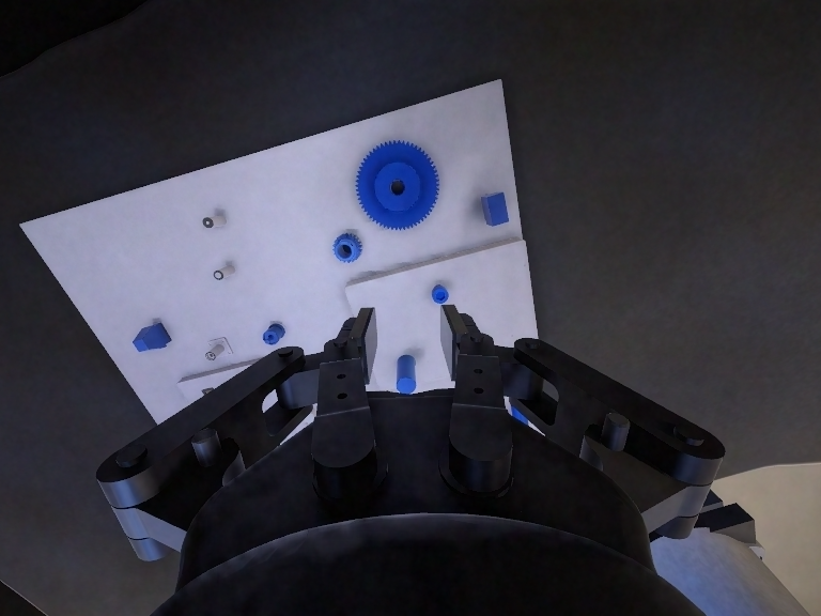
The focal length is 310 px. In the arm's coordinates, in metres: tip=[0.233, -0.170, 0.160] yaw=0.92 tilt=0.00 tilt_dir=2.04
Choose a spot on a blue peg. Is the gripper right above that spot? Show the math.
Blue peg: at (402, 368)
Where the gripper would land: (406, 276)
Error right in the image ≈ -0.006 m
Error up in the image ≈ -0.073 m
Image right, in the arm's axes = (cos(yaw), sin(yaw)) = (cos(0.92), sin(0.92)) = (0.606, 0.796)
Image up, in the arm's axes = (-sin(yaw), cos(yaw)) = (-0.796, 0.606)
Move = error right × image right + error up × image up = -0.006 × (0.606, 0.796) + (-0.073) × (-0.796, 0.606) = (0.054, -0.049) m
New position = tip + move = (0.233, -0.170) + (0.054, -0.049) = (0.287, -0.219) m
Length of the move = √(0.054² + (-0.049)²) = 0.073 m
Lined up (within 0.02 m)? 0.073 ≥ 0.02, so no
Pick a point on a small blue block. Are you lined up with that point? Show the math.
Small blue block: at (150, 337)
Where the gripper would land: (406, 276)
Error right in the image ≈ -0.216 m
Error up in the image ≈ -0.044 m
Image right, in the arm's axes = (cos(yaw), sin(yaw)) = (cos(0.92), sin(0.92)) = (0.606, 0.796)
Image up, in the arm's axes = (-sin(yaw), cos(yaw)) = (-0.796, 0.606)
Move = error right × image right + error up × image up = -0.216 × (0.606, 0.796) + (-0.044) × (-0.796, 0.606) = (-0.096, -0.199) m
New position = tip + move = (0.233, -0.170) + (-0.096, -0.199) = (0.137, -0.369) m
Length of the move = √((-0.096)² + (-0.199)²) = 0.221 m
Lined up (within 0.02 m)? 0.221 ≥ 0.02, so no
